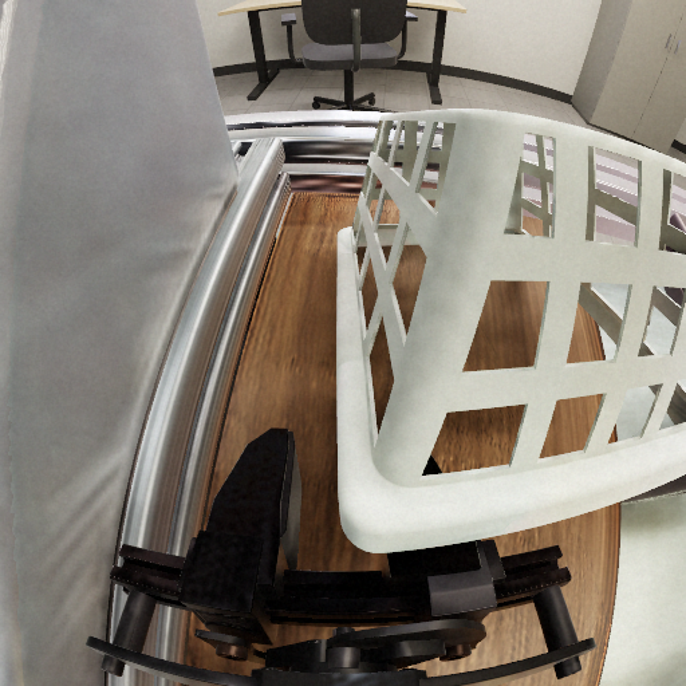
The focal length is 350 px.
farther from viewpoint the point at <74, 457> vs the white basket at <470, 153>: The point at <74, 457>.
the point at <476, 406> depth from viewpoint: 47 mm.
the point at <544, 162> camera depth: 108 mm.
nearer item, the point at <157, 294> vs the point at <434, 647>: The point at <434, 647>.
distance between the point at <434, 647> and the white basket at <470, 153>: 72 mm.
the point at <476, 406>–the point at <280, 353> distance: 109 mm.
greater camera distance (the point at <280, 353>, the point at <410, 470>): The point at <280, 353>.
